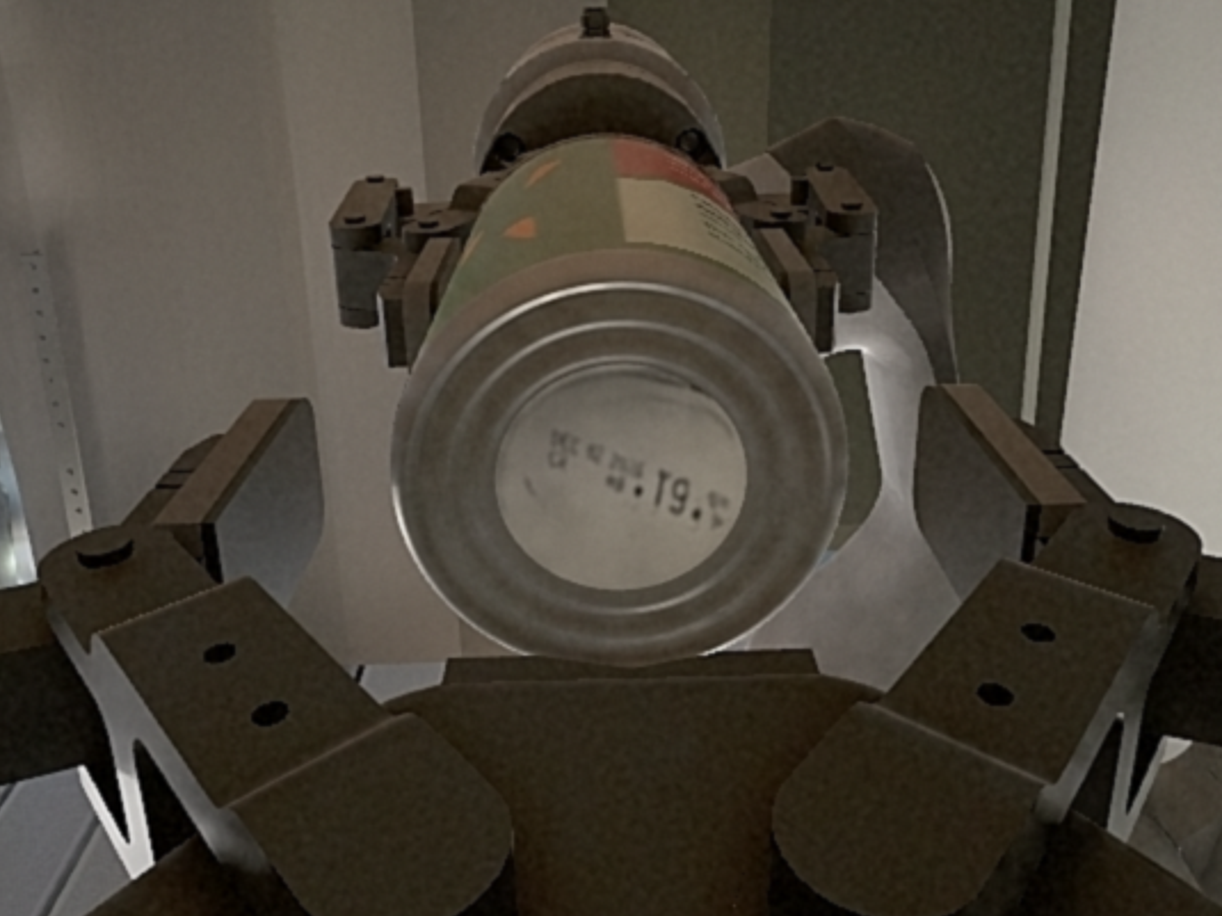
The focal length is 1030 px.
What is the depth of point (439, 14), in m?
1.91
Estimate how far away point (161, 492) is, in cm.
12.2
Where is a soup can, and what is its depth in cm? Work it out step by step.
Position in the image: (599, 517)
Endpoints: (429, 331), (842, 503)
Size in the image = √((842 - 429)² + (503 - 331)²) = 447 px
Actual size ≈ 6.2 cm
Depth = focal length · actual size / size in the image = 1030 · 6.2 / 447 = 14.3 cm
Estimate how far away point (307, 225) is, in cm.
202.2
